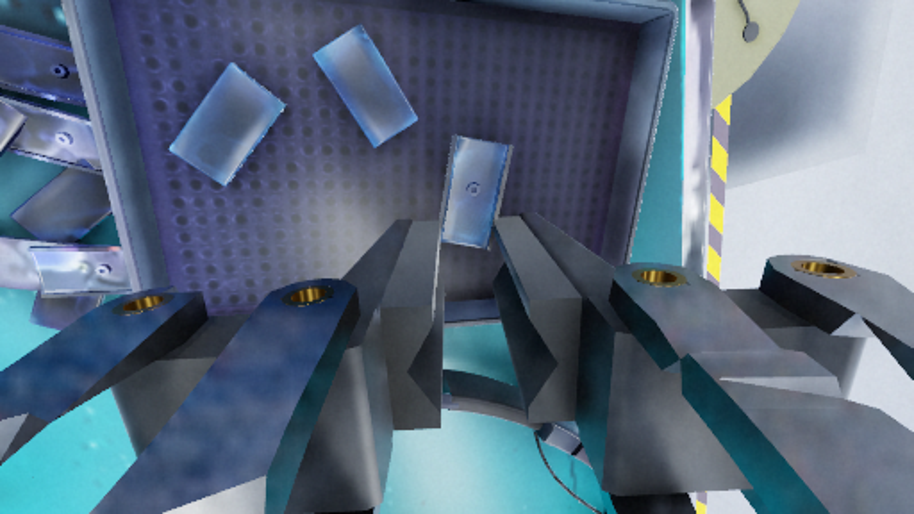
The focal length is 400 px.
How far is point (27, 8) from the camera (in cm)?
10.2
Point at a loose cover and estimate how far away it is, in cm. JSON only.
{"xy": [215, 125], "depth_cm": 10.2}
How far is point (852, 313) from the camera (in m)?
0.039
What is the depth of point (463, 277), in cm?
13.8
